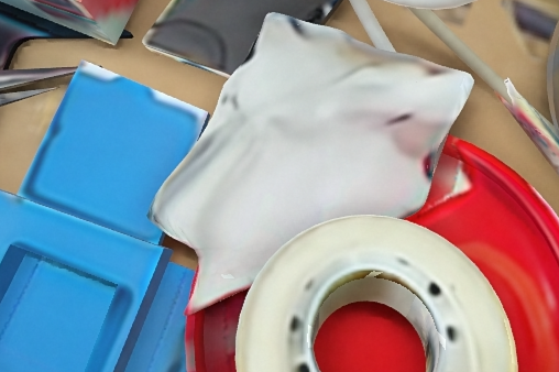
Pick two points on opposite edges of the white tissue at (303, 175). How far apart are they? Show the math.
Physical span ≈ 7.3 cm
Edge pixels: (229, 297), (382, 49)
Span in the image = √((382 - 229)² + (297 - 49)²) = 291 px
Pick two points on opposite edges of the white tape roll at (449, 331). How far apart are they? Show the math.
Physical span ≈ 5.3 cm
Edge pixels: (237, 329), (511, 329)
Span in the image = 511 - 237 = 274 px
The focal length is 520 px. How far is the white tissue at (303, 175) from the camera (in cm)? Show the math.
Distance from the camera = focal length × physical span / span in the image = 520 × 7.3 / 291 = 13.0 cm
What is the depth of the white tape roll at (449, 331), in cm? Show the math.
Distance from the camera = focal length × physical span / span in the image = 520 × 5.3 / 274 = 10.1 cm
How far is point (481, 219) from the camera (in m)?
0.140
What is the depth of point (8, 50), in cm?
15.7
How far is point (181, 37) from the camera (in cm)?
15.6
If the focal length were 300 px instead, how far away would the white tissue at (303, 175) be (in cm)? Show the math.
Distance from the camera = focal length × physical span / span in the image = 300 × 7.3 / 291 = 7.5 cm
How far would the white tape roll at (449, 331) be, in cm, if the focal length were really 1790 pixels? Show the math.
Distance from the camera = focal length × physical span / span in the image = 1790 × 5.3 / 274 = 34.6 cm
